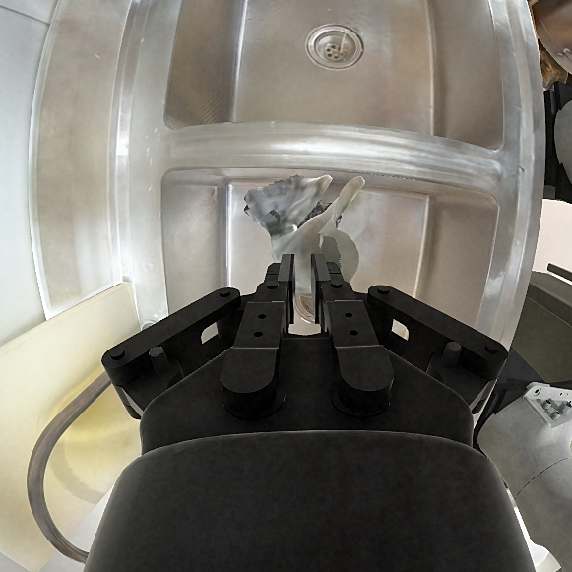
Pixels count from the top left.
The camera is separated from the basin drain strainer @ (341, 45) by 448 mm.
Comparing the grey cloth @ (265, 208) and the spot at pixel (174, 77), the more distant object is the spot at pixel (174, 77).
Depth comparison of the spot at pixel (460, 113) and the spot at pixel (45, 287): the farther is the spot at pixel (460, 113).
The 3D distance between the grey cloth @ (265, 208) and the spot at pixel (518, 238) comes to 305 mm.
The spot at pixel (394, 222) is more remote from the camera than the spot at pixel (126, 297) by 161 mm.
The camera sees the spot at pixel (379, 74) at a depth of 431 mm.
